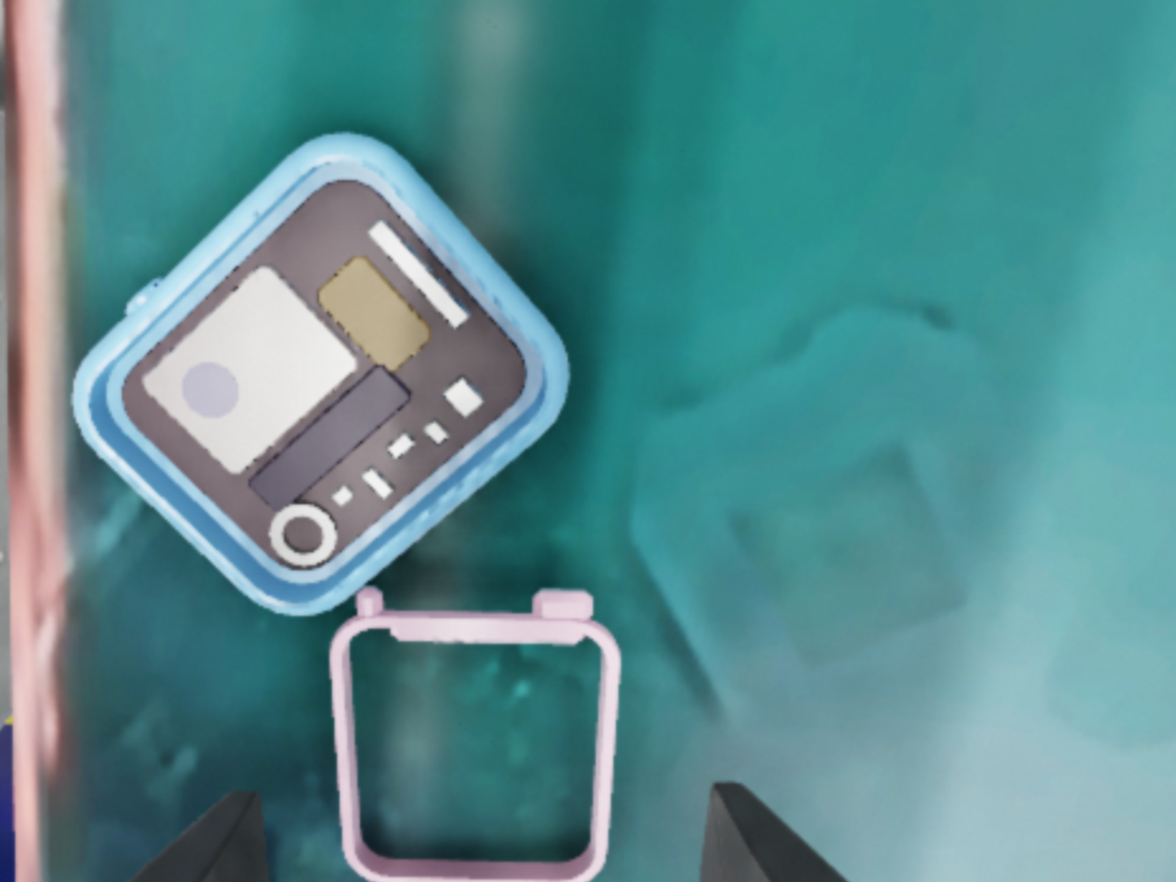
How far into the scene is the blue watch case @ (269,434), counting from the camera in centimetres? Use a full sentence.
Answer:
The camera is separated from the blue watch case @ (269,434) by 12 centimetres.
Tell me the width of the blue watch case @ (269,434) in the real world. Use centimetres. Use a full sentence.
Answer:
In reality, the blue watch case @ (269,434) is 5 centimetres wide.
